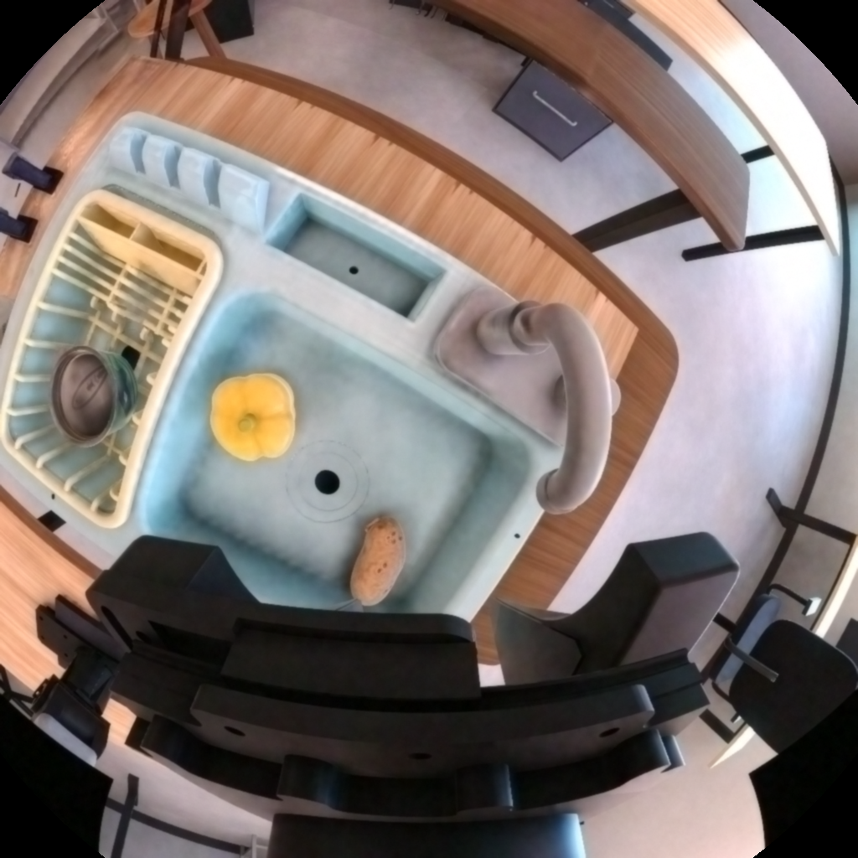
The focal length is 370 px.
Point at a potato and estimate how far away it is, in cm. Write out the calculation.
Pixel: (386, 534)
Endpoints: (358, 556), (402, 568)
Apparent size = √((402 − 358)² + (568 − 556)²) = 46 px
Actual size ≈ 3.2 cm
Distance from the camera = focal length × actual size / apparent size = 370 × 3.2 / 46 = 25.7 cm
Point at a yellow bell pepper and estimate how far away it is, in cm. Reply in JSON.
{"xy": [269, 415], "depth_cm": 18.4}
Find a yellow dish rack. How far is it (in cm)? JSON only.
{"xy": [146, 240], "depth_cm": 15.5}
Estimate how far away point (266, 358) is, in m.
0.227
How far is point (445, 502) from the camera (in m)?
0.274
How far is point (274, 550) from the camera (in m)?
0.250
